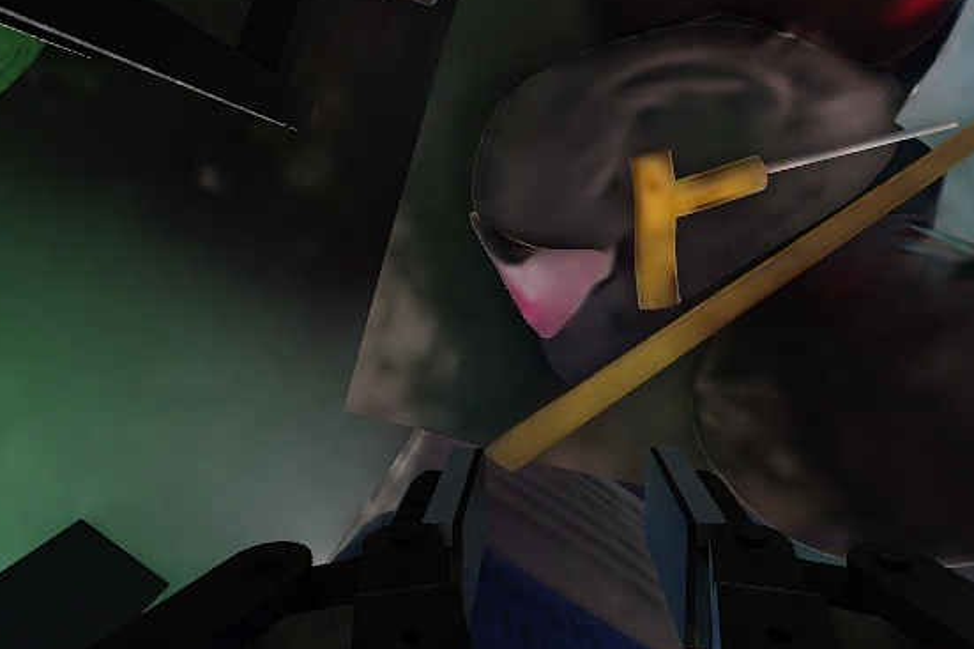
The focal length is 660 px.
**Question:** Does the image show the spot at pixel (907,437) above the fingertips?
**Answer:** Yes

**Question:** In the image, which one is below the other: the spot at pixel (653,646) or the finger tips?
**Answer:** The spot at pixel (653,646)

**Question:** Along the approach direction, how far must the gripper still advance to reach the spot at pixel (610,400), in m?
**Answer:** 0.166 m

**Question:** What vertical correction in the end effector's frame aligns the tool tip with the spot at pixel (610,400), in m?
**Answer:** Down: 0.028 m

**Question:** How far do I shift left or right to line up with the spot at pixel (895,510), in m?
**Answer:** Right: 0.166 m

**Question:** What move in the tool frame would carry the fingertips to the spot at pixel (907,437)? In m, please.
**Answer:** Right: 0.167 m, then down: 0.045 m, then forward: 0.164 m

